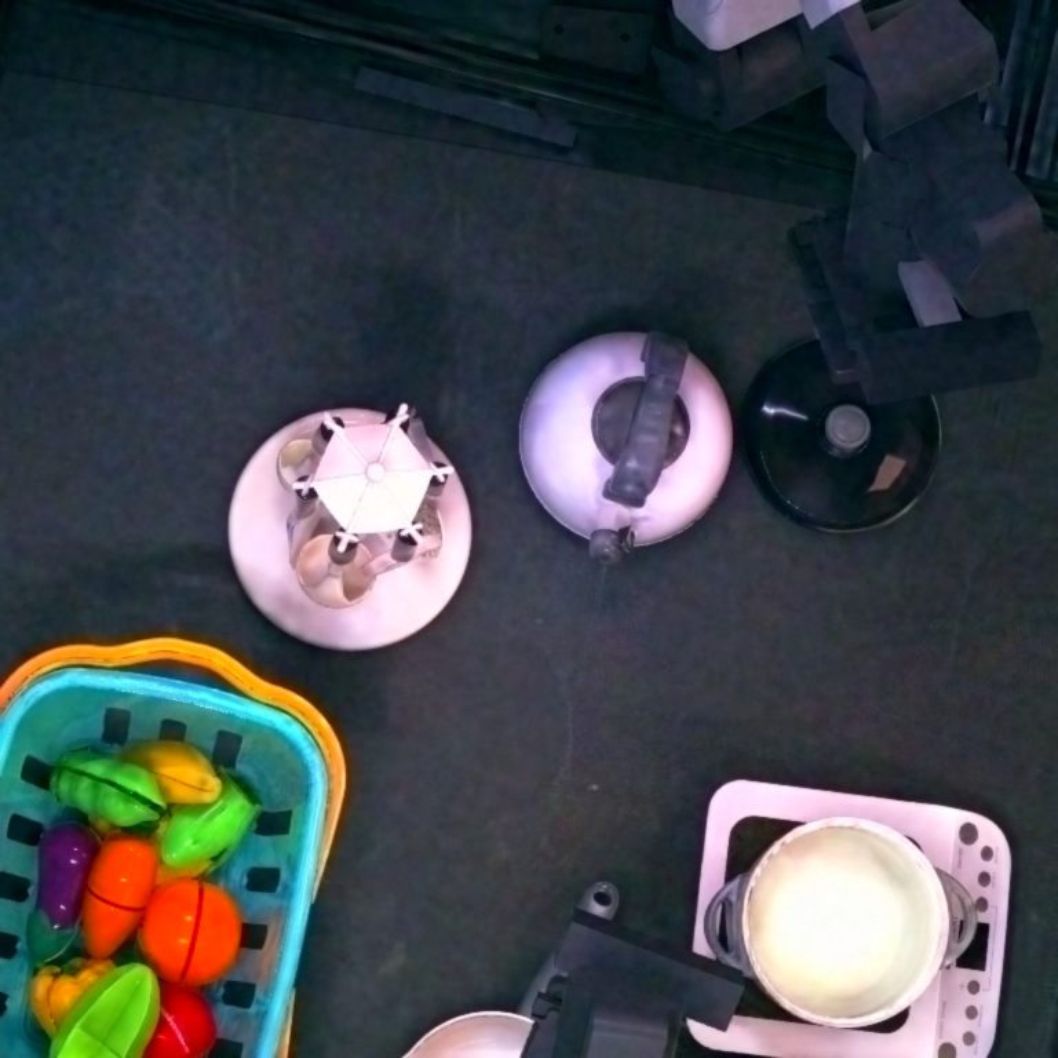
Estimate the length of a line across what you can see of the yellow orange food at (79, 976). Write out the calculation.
Real span ~ 4.1 cm
Edge pixels: (49, 1008), (98, 958)
Apparent span = sqrt((98 - 49)**2 + (1008 - 958)**2) = 70 px
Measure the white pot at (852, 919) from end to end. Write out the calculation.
Real span ~ 11.9 cm
Edge pixels: (766, 995), (915, 846)
Apparent span = sqrt((915 - 766)**2 + (995 - 846)**2) = 211 px
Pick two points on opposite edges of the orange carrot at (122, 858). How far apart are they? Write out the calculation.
Real span ~ 3.4 cm
Edge pixels: (99, 851), (158, 869)
Apparent span = sqrt((158 - 99)**2 + (869 - 851)**2) = 62 px
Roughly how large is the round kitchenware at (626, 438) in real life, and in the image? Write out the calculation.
Real span ~ 12.4 cm
Edge pixels: (537, 498), (716, 379)
Apparent span = sqrt((716 - 537)**2 + (498 - 379)**2) = 215 px
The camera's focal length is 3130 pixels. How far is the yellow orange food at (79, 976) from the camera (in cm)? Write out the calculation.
Depth = focal length * real span / apparent span = 3130 * 4.1 / 70 = 183.3 cm
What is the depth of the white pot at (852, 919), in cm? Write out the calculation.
Depth = focal length * real span / apparent span = 3130 * 11.9 / 211 = 176.5 cm
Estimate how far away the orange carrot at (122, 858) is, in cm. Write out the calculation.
Depth = focal length * real span / apparent span = 3130 * 3.4 / 62 = 171.6 cm
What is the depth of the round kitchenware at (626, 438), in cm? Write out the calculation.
Depth = focal length * real span / apparent span = 3130 * 12.4 / 215 = 180.5 cm
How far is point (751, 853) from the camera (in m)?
1.78
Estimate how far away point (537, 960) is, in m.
1.79
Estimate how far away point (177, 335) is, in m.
1.82
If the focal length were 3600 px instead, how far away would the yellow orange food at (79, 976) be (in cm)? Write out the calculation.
Depth = focal length * real span / apparent span = 3600 * 4.1 / 70 = 210.9 cm
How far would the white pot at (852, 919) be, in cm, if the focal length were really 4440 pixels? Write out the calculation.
Depth = focal length * real span / apparent span = 4440 * 11.9 / 211 = 250.4 cm
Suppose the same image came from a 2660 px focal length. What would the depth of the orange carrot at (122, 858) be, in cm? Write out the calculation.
Depth = focal length * real span / apparent span = 2660 * 3.4 / 62 = 145.9 cm
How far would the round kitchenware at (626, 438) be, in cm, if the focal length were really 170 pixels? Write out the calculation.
Depth = focal length * real span / apparent span = 170 * 12.4 / 215 = 9.8 cm
